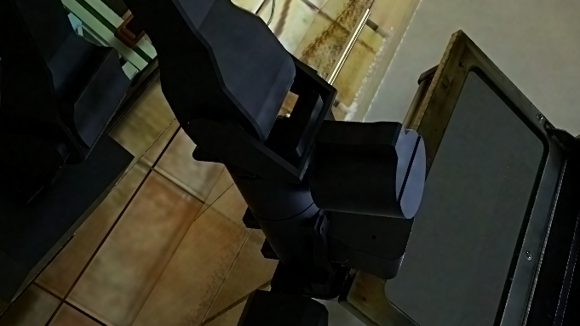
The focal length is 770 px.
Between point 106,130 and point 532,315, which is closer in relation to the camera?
point 532,315

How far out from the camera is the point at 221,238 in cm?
118.2

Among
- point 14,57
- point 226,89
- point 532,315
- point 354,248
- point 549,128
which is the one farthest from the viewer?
point 549,128

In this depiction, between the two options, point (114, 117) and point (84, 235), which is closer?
point (114, 117)

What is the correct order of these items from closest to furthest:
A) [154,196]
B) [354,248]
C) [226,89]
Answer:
[226,89]
[354,248]
[154,196]

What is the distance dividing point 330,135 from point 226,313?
42.9 cm

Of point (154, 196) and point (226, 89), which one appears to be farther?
point (154, 196)

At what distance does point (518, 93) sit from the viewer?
84.0 cm

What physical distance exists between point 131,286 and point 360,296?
1071 millimetres

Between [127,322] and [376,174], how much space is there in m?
1.223

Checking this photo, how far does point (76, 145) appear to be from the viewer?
0.534m

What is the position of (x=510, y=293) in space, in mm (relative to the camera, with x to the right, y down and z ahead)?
(215, 127, 740)

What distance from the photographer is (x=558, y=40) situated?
1059 millimetres

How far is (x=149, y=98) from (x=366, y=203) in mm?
493

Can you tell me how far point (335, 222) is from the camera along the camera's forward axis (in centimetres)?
55.2

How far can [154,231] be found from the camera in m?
1.689

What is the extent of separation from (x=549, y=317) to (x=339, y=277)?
278mm

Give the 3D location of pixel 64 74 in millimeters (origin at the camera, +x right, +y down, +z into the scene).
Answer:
(-148, -58, 515)

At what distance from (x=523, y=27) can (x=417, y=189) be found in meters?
0.617

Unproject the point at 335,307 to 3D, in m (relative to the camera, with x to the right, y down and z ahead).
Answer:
(0.044, 0.138, 0.732)

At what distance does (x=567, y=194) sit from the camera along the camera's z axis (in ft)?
2.732

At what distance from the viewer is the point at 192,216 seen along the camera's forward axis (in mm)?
1745

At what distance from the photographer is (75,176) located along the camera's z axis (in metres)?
0.670
